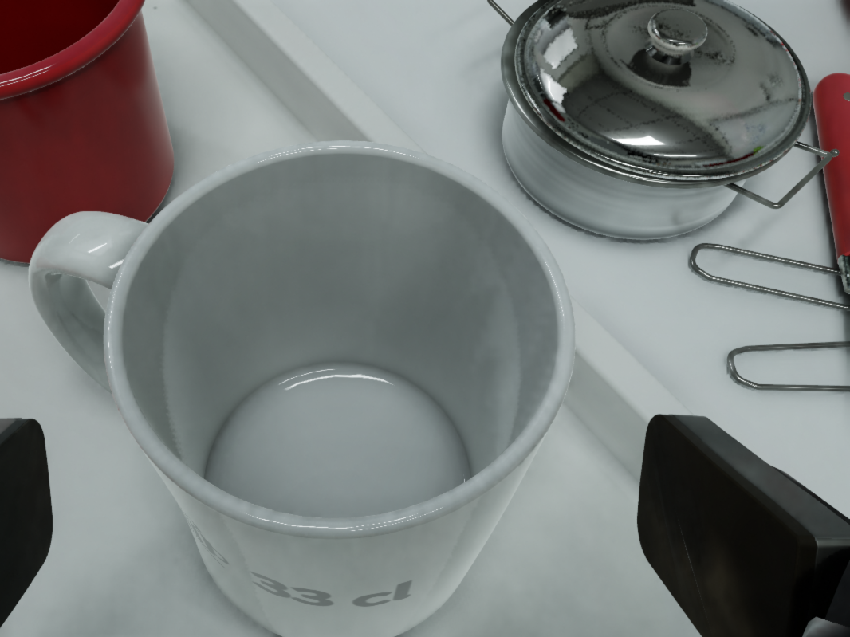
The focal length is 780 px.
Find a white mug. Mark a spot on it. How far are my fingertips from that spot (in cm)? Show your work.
Where the fingertips would meet: at (343, 437), depth ≈ 12.5 cm
White mug: at (294, 410), depth ≈ 22.4 cm
Ahead = object depth - fingertip depth = 22.4 - 12.5 = 9.9 cm
Right of the fingertips ≈ -1.4 cm
Down from the fingertips ≈ 0.7 cm
Total distance = √(ahead² + right² + down²) = √(9.9² + (-1.4)² + 0.7²) = 10.0 cm
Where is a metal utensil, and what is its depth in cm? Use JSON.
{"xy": [821, 302], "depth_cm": 25.5}
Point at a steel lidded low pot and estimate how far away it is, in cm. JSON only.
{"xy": [608, 189], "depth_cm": 25.1}
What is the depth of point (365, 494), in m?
0.210
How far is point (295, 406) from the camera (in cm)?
22.5
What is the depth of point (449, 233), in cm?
16.7
